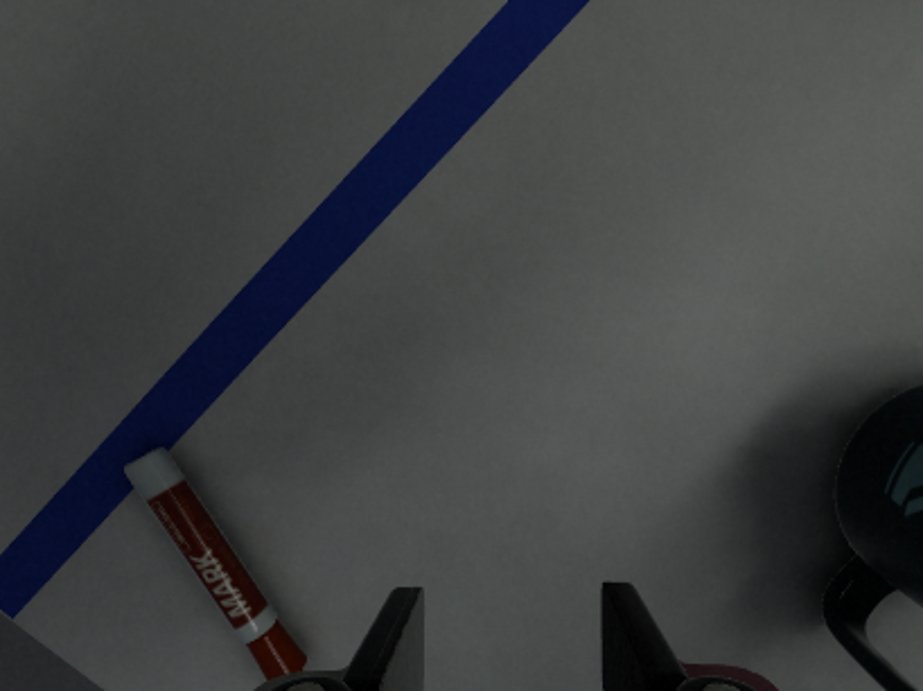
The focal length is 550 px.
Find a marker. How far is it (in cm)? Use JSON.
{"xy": [172, 488], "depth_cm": 22.6}
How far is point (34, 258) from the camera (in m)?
0.224
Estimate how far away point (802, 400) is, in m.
0.244
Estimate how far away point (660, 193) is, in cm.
22.9
